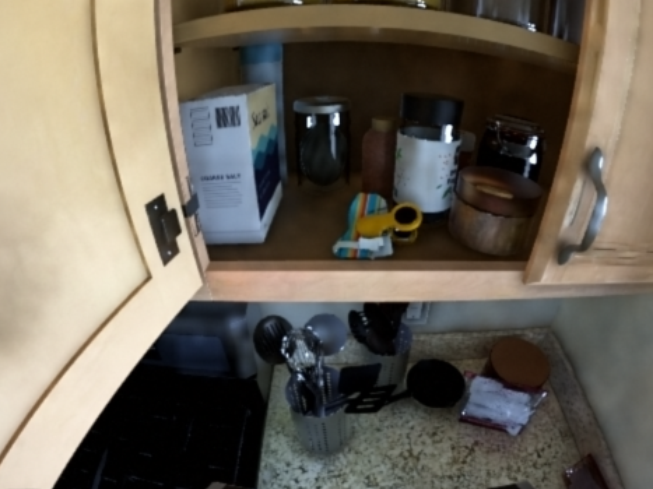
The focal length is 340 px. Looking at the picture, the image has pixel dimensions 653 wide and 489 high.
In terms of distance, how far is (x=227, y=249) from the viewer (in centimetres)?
37.8

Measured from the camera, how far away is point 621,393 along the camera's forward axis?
450 millimetres

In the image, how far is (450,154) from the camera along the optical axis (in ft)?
1.14

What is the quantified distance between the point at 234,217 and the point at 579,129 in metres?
0.35

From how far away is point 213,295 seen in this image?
0.35 metres

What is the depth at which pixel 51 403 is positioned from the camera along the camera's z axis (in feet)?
0.52

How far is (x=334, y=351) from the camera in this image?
2.097 ft

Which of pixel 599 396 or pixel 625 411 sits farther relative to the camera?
pixel 599 396

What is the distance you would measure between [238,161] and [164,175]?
3.52 inches

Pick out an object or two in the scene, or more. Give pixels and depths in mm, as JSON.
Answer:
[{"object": "spatula", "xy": [383, 397], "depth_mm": 477}, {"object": "round wooden box", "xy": [477, 210], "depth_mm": 336}, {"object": "glass jar", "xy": [326, 176], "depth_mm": 472}, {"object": "small packet", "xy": [381, 229], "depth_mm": 355}]

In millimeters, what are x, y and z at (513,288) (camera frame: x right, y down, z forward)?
(206, 46, 329)

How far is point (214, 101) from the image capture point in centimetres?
30.0

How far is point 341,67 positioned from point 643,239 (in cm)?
49.0

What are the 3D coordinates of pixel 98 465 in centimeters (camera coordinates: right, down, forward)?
(-55.6, 48.9, 54.3)

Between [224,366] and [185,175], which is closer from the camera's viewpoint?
[185,175]

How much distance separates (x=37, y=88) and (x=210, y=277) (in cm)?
24.7

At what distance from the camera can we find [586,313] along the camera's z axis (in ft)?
2.03

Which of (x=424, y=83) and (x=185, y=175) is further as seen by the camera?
(x=424, y=83)
